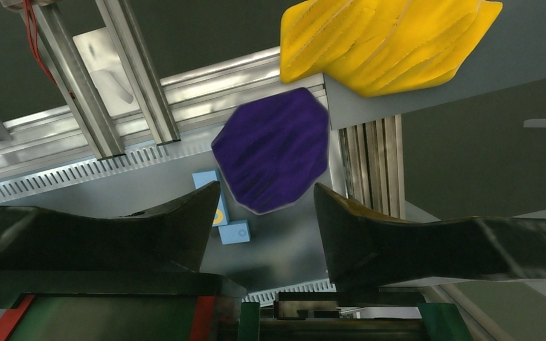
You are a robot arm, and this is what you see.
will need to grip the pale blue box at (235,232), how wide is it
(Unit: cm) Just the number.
5.8
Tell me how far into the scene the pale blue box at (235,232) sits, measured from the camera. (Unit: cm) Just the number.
33.4
